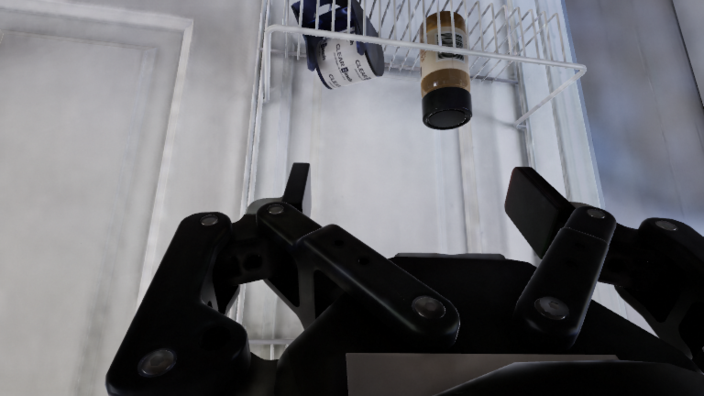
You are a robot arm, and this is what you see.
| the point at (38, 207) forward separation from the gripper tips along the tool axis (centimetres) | 14.5 |
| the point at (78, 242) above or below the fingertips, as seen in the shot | below |
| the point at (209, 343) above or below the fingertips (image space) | below |
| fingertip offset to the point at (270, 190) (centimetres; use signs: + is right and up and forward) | (-10.1, -10.5, +18.0) |
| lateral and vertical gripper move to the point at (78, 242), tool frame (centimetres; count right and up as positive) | (-26.7, -12.7) |
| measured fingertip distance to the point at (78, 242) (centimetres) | 32.1 |
